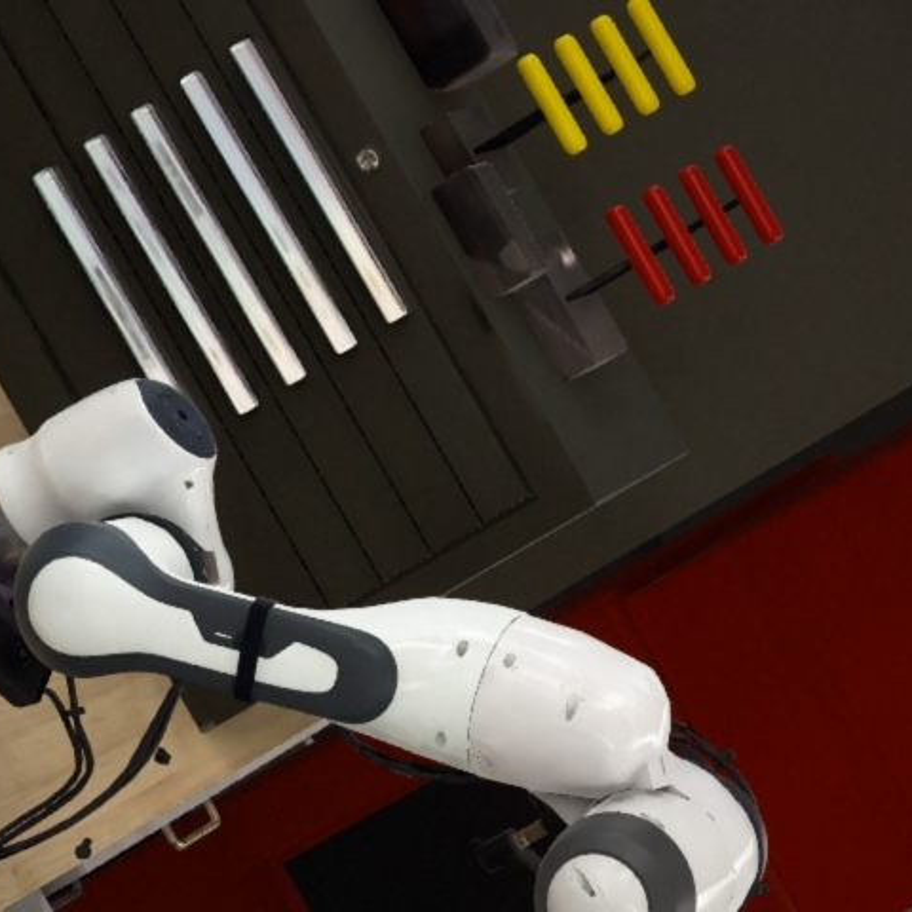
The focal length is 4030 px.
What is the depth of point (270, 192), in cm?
337.3
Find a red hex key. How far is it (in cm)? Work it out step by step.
Position in the image: (702, 270)
Opposite edges: (642, 194), (694, 284)
Span in pixels = sqrt((694 - 642)**2 + (284 - 194)**2) = 104 px
Real span ~ 8.8 cm
Depth = focal length * real span / span in pixels = 4030 * 8.8 / 104 = 341.0 cm
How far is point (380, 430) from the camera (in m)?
3.375
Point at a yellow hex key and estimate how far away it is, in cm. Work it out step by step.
Position in the image: (574, 145)
Opposite edges: (473, 150), (562, 98)
Span in pixels = sqrt((562 - 473)**2 + (150 - 98)**2) = 103 px
Real span ~ 9.1 cm
Depth = focal length * real span / span in pixels = 4030 * 9.1 / 103 = 356.0 cm
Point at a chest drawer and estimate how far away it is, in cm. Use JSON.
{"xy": [265, 318], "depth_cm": 337.9}
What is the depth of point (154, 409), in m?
2.659
